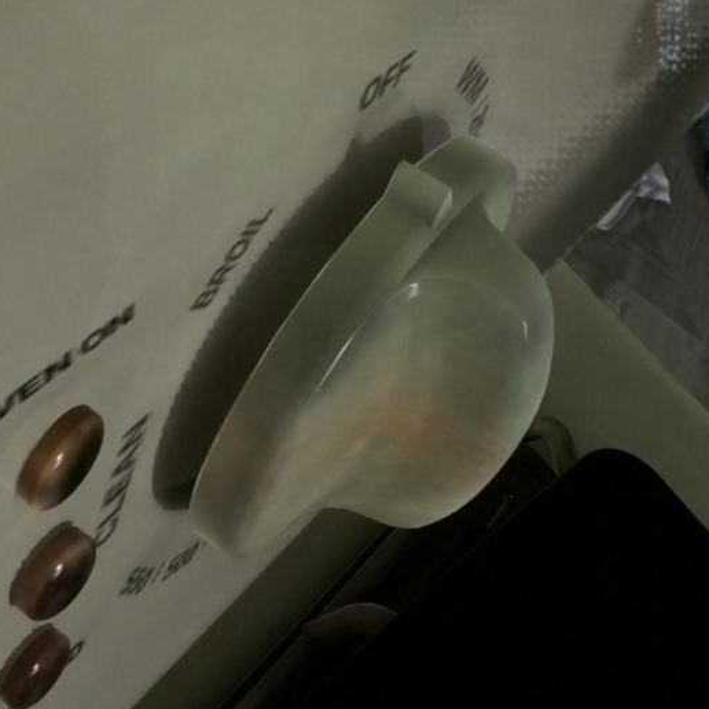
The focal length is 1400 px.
Input: the depth at point <329, 66>? Use a full sentence.
Output: Relative to the camera, point <329, 66> sits at a depth of 5 inches.
Input: Nearer to camera: point <620, 296>, or the oven knob at <430, 337>? Use a full sentence.
Output: Measured from the camera, the closer of point <620, 296> and the oven knob at <430, 337> is the oven knob at <430, 337>.
Input: Tell me if point <245, 646> is beyond 30 inches from the camera.
Output: no
Input: which is nearer, point <590, 215> or point <355, 473>
Use a full sentence.
Output: Of point <590, 215> and point <355, 473>, the lower depth value goes to point <355, 473>.
Input: distance from camera to point <25, 362>? Use a full sentence.
Output: From the viewpoint of this photo, point <25, 362> is 4 inches away.
